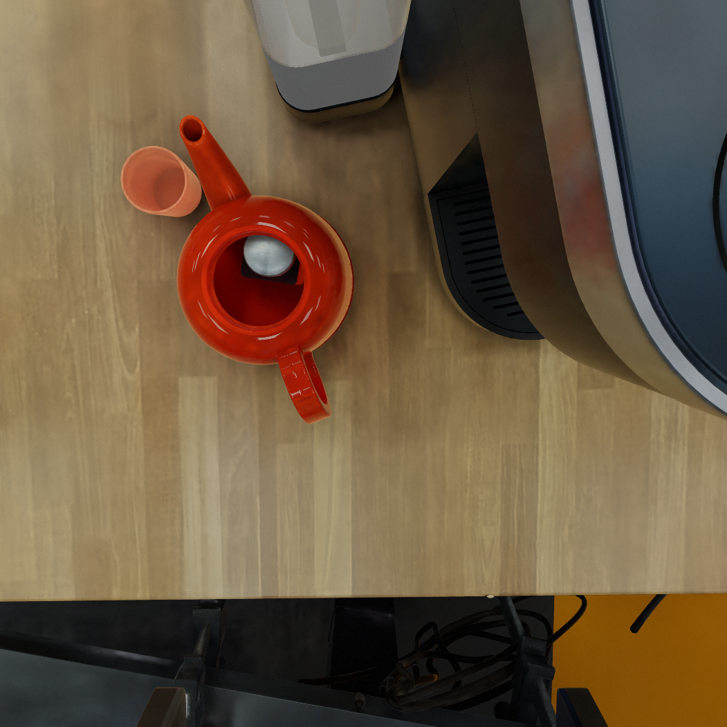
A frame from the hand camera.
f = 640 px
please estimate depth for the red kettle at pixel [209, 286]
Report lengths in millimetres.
Close to 366 millimetres.
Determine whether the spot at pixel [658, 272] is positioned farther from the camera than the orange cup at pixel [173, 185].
no
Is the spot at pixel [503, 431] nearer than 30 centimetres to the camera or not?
no
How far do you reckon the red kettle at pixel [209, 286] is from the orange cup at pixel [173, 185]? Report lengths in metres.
Roughly 0.109 metres.
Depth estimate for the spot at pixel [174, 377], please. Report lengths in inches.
About 17.7 inches from the camera.
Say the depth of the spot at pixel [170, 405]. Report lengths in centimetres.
That's 45.3 centimetres.
